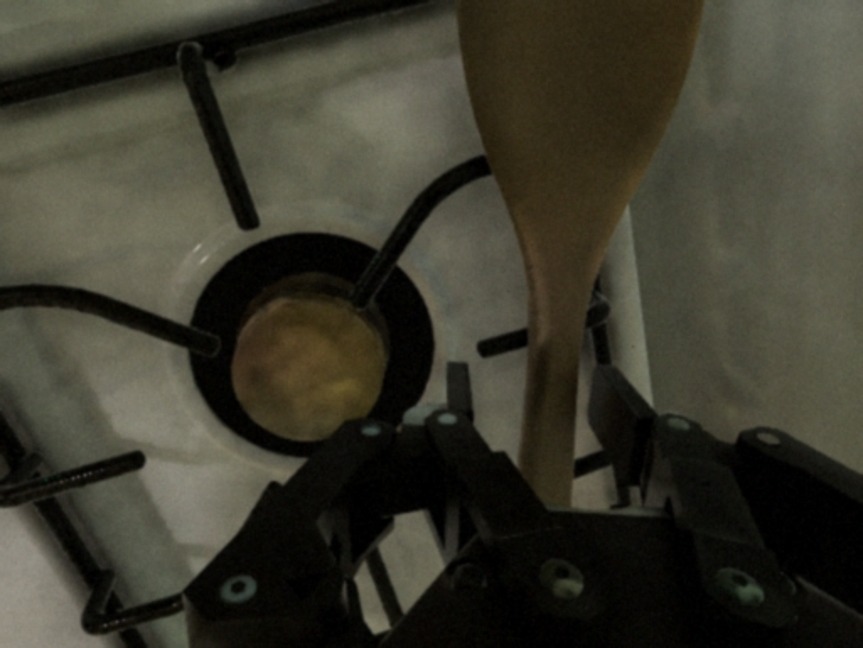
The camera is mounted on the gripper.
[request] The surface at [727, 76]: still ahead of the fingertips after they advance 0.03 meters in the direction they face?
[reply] yes
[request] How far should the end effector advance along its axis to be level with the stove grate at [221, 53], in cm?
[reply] Still 1.2 centimeters.
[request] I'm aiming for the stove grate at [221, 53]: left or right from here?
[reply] Hmm, left.
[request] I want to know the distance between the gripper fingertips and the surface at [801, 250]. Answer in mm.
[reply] 114 millimeters away.
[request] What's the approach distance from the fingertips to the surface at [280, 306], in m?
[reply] Around 0.023 meters to go.
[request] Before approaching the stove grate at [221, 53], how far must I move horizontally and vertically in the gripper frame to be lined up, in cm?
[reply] In the end effector's frame, pointing the fingers straight at the stove grate at [221, 53] calls for a shift of 9.7 centimeters to the left and 10.6 centimeters up.
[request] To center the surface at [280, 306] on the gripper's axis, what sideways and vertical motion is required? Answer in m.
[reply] In gripper coordinates, pointing the fingers straight at the surface at [280, 306] calls for a shift of 0.090 meters to the left and 0.023 meters up.
